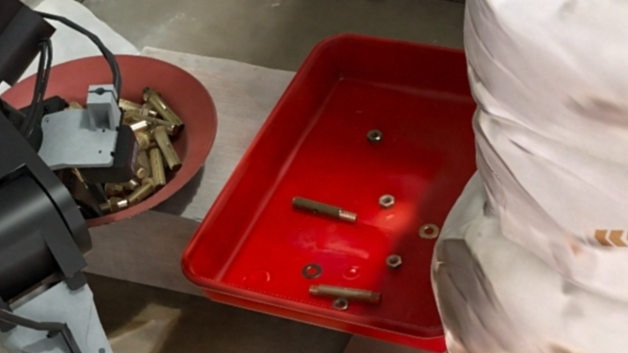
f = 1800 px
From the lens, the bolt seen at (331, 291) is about 5 feet away.
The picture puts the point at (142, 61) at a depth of 5 feet.
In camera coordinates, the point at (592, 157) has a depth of 4 feet.
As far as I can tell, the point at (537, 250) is 4 feet from the camera.
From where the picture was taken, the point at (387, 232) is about 5 feet away.
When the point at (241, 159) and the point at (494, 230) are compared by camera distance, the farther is the point at (241, 159).
